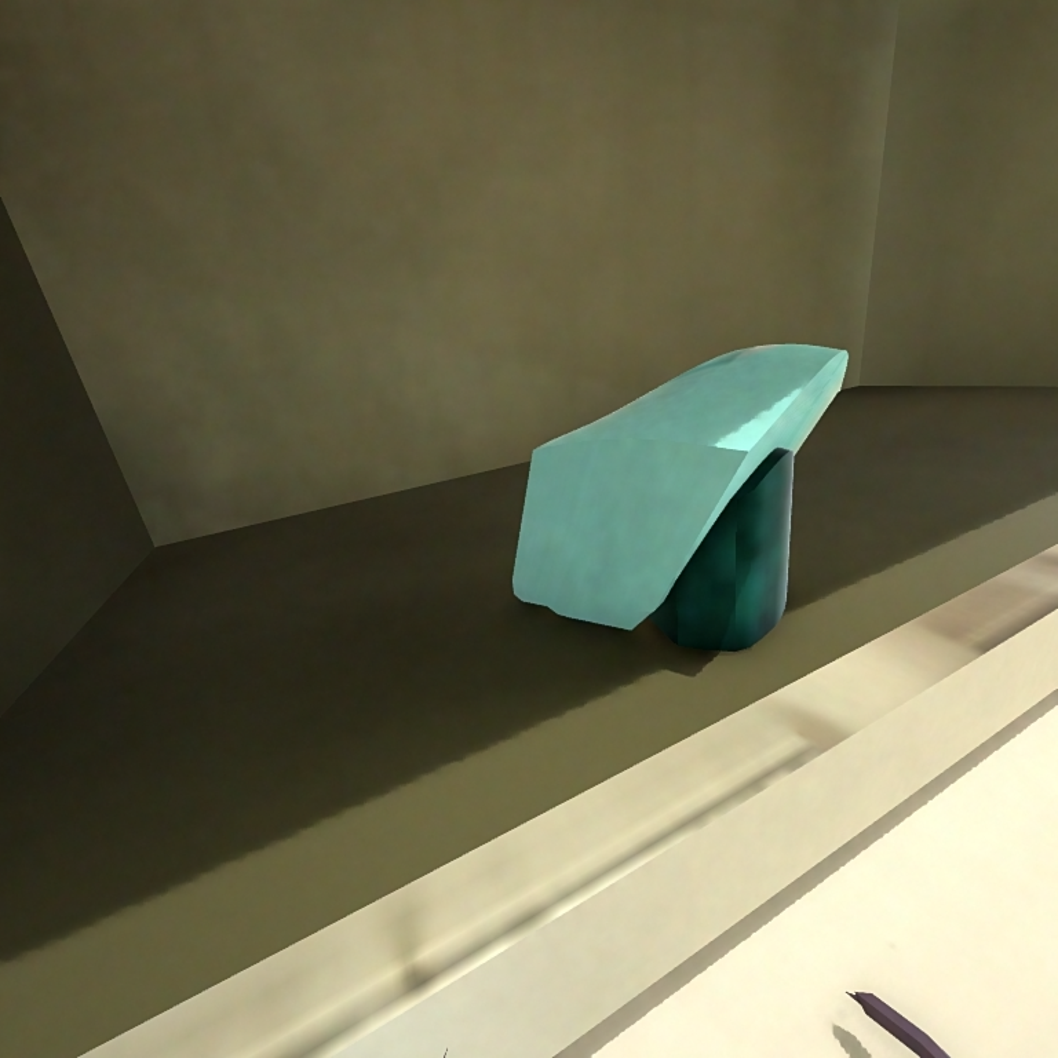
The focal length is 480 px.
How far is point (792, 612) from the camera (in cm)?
26.7
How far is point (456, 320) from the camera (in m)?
0.63
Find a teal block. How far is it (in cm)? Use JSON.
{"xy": [649, 495], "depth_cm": 20.6}
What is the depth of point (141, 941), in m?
0.15
